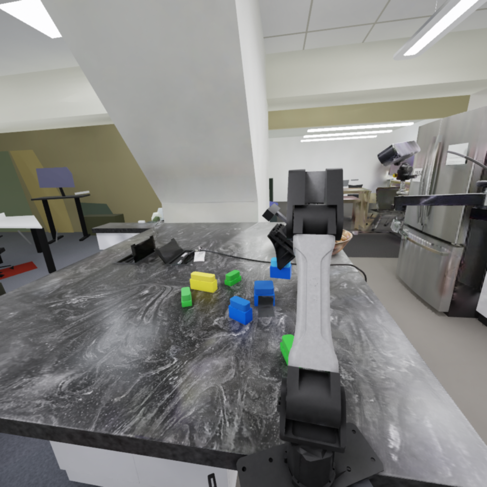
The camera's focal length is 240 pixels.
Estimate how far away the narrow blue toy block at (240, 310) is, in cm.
66.5
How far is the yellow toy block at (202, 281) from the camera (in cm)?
86.6
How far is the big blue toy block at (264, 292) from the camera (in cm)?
76.8
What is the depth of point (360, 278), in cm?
90.2
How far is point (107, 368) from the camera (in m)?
0.53
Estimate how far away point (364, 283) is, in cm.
86.1
